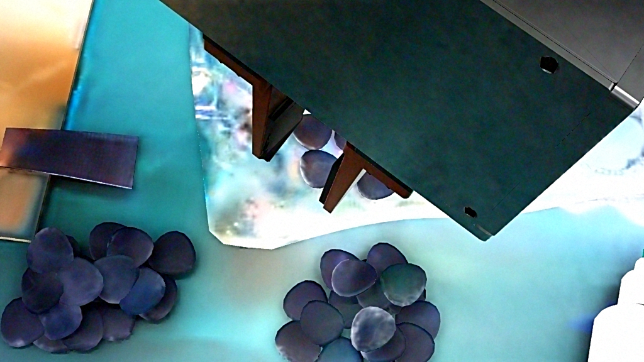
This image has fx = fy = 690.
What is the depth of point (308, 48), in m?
0.195
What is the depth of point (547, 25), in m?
0.143
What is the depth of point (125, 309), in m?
0.281
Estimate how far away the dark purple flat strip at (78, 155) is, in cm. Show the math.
Real size ≈ 5.7 cm
Edge pixels: (1, 146), (135, 162)
Apparent size = √((135 − 1)² + (162 − 146)²) = 135 px
Distance from the camera = focal length × real size ÷ apparent size = 690 × 5.7 ÷ 135 = 29.1 cm
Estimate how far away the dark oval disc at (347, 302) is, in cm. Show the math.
Real size ≈ 6.4 cm
Edge pixels: (283, 302), (429, 302)
Apparent size = 429 − 283 = 146 px
Distance from the camera = focal length × real size ÷ apparent size = 690 × 6.4 ÷ 146 = 30.2 cm
